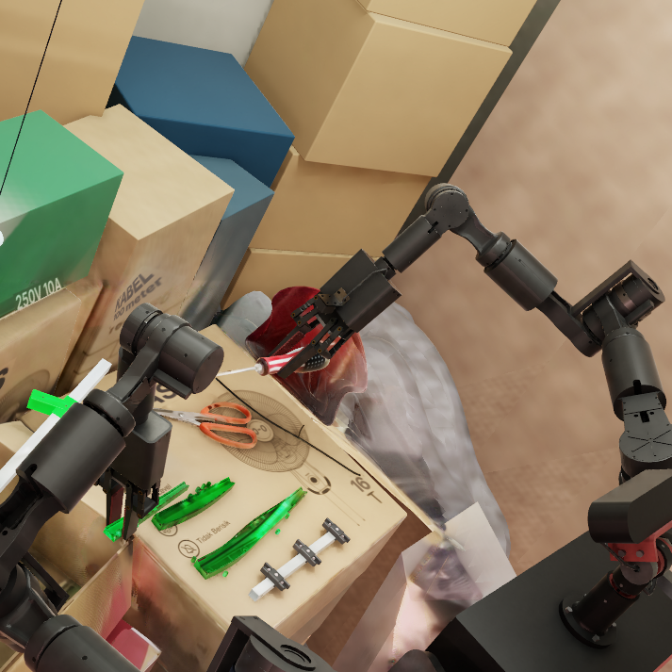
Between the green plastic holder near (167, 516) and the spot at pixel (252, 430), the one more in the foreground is the green plastic holder near (167, 516).
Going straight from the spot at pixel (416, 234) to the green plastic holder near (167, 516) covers 0.58 metres.
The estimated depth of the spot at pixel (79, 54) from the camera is 1.76 metres.
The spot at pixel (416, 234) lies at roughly 1.72 metres from the camera.
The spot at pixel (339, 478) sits 1.95 metres from the camera.
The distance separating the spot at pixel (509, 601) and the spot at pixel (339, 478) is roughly 0.82 metres.
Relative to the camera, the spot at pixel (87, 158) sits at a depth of 1.54 metres.
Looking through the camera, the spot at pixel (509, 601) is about 1.15 metres away.
